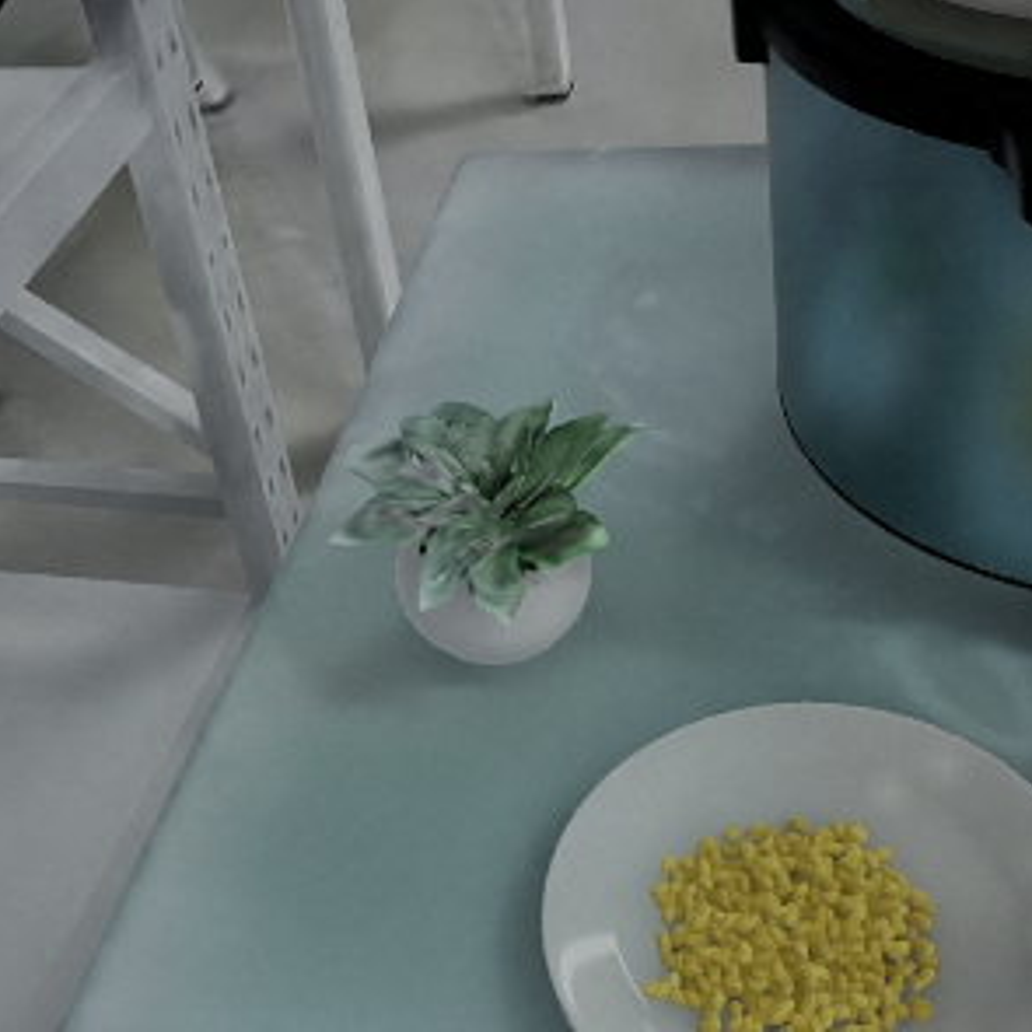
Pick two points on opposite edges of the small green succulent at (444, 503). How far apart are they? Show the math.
Real size ≈ 8.9 cm
Edges: (343, 467), (590, 555)
Apparent size = √((590 - 343)² + (555 - 467)²) = 262 px
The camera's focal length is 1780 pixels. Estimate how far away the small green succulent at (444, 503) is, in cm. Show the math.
Depth = focal length × real size / apparent size = 1780 × 8.9 / 262 = 60.5 cm
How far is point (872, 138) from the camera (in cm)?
52.0
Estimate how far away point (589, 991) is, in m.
0.486
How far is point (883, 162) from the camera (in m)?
0.521
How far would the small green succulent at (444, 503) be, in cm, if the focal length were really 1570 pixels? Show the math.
Depth = focal length × real size / apparent size = 1570 × 8.9 / 262 = 53.3 cm
